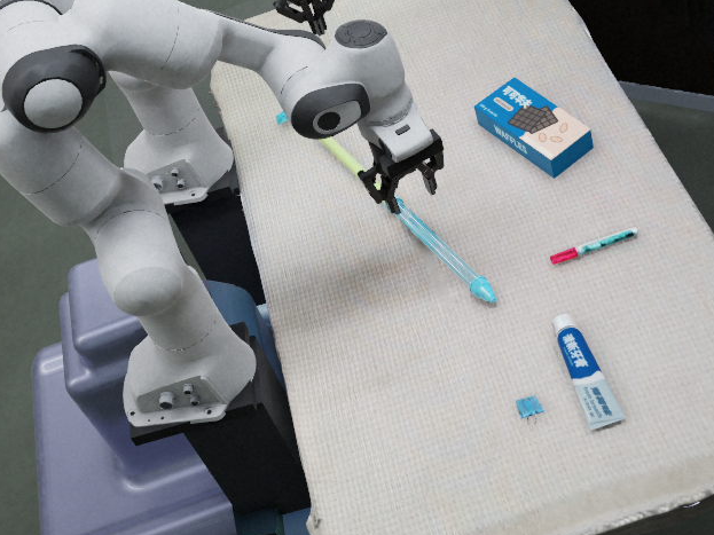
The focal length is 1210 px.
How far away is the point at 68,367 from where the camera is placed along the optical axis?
2.15 meters

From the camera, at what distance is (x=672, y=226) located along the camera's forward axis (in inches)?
76.20

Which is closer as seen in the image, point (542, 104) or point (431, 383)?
point (431, 383)

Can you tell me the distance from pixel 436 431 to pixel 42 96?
0.77m

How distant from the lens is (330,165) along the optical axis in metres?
2.23

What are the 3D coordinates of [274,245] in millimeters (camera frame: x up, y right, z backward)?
(38, -145, -2139)

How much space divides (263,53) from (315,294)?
49.1 centimetres

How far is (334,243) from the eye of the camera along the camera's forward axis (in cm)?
210.5

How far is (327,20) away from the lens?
2520 millimetres

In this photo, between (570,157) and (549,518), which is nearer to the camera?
(549,518)

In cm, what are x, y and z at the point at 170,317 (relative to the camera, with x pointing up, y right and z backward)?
(-7.3, -27.1, -176.5)

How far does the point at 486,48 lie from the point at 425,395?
31.34 inches

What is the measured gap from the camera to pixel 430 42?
93.90 inches

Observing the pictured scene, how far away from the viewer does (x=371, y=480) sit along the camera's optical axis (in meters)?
1.78

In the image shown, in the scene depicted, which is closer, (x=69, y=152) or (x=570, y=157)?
(x=69, y=152)

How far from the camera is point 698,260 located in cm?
187.9

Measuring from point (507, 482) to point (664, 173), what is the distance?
623 mm
